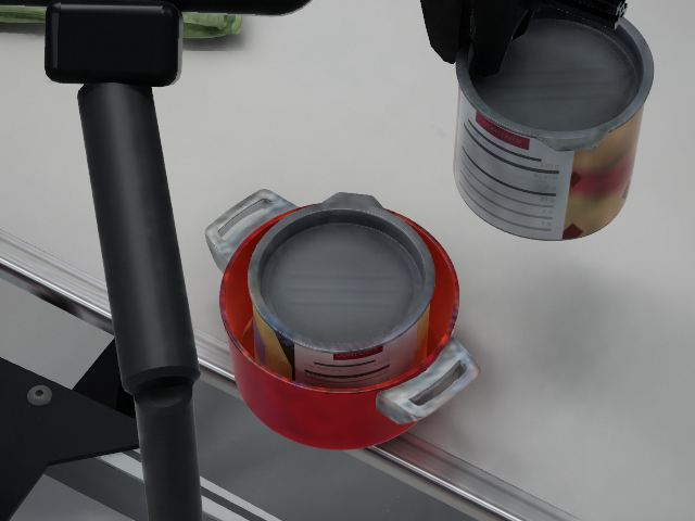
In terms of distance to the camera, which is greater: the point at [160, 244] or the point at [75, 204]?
The point at [75, 204], I'd say.

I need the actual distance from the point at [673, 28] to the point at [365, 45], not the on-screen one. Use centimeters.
The distance is about 13 cm.

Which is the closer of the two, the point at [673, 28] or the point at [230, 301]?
The point at [230, 301] is closest.

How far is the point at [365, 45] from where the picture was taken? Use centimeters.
The depth is 98 cm.

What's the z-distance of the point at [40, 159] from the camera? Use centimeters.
94 cm.

